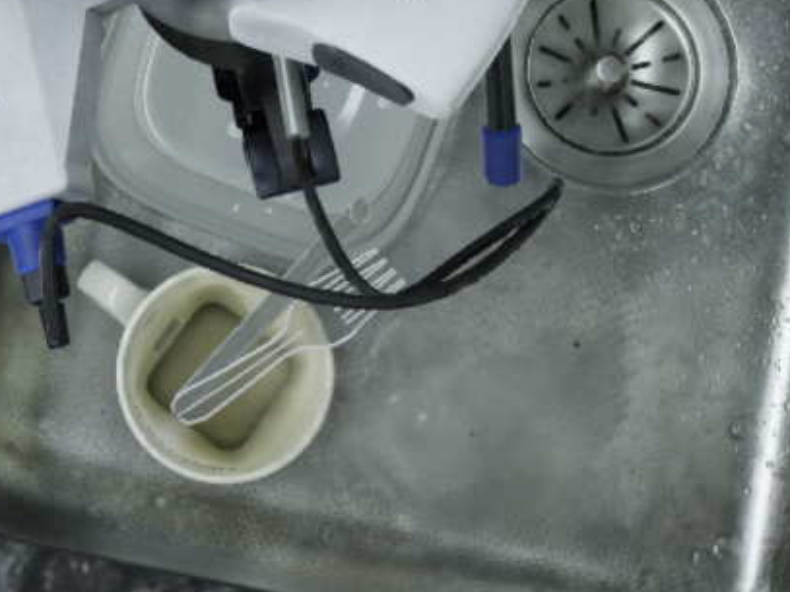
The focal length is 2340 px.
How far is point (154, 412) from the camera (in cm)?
106.9
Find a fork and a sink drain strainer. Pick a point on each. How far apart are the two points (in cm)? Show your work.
Fork: at (222, 385), depth: about 104.4 cm
Sink drain strainer: at (629, 90), depth: about 115.5 cm
Offset across the image: about 23.7 cm
Depth offset = 115.5 - 104.4 = 11.1 cm
Distance = sqrt(offset across the image^2 + depth offset^2) = sqrt(23.7^2 + 11.1^2) = 26.2 cm
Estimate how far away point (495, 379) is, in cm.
110.6
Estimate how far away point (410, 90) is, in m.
0.642
